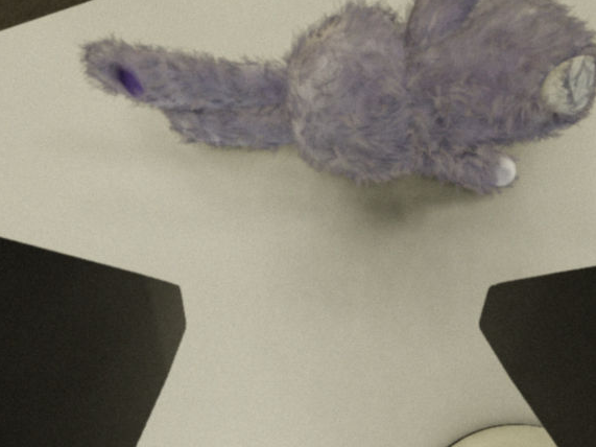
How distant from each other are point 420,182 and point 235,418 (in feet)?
0.750

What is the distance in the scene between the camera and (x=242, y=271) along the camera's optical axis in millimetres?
280

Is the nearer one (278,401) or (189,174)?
(278,401)

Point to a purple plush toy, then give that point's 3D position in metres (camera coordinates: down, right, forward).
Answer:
(372, 98), at (-0.080, 0.047, 0.235)

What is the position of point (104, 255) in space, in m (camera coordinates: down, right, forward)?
(0.024, -0.148, 0.283)

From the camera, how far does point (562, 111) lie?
0.215m

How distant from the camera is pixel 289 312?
0.875 ft

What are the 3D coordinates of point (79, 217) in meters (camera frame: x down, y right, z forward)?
(-0.005, -0.175, 0.296)

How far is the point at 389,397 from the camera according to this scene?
0.802 ft

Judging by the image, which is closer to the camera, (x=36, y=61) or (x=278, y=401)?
(x=278, y=401)

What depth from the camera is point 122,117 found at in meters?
0.341

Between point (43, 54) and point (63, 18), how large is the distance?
0.058 meters

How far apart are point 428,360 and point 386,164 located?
0.138 metres

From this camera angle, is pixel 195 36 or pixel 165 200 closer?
pixel 165 200

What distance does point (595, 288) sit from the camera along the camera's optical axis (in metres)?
0.052

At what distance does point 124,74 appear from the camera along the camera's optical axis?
269 millimetres

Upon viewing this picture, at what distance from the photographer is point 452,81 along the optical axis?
23.1 cm

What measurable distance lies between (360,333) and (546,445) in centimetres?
12.1
